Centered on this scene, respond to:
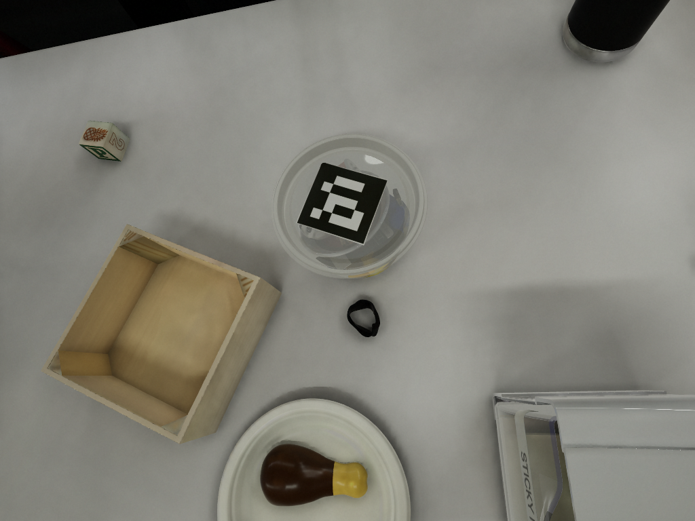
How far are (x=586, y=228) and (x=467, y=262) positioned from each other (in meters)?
0.110

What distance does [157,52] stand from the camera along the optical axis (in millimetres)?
465

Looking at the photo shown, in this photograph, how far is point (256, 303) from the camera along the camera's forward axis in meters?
0.314

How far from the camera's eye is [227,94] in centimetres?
43.5

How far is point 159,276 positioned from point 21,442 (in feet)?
0.624

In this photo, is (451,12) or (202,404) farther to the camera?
(451,12)

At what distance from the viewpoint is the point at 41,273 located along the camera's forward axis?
1.305ft

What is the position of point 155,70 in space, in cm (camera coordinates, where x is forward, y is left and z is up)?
(45.7, 22.8, 22.5)

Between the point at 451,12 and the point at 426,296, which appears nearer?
the point at 426,296

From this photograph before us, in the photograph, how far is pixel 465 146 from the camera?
383 millimetres

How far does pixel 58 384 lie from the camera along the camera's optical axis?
1.188 feet

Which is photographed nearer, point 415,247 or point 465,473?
point 465,473

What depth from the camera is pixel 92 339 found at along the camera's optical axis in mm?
335

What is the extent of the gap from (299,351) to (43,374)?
24.9 centimetres

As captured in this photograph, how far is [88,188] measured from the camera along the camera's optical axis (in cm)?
42.1

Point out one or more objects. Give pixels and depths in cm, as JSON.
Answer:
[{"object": "small toy cube", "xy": [98, 144], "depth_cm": 39.9}, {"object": "clear round lid", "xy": [353, 227], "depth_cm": 29.2}, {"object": "wooden box", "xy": [197, 338], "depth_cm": 35.4}]

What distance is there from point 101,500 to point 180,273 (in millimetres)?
203

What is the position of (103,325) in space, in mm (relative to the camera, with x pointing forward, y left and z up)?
(341, 216, -57)
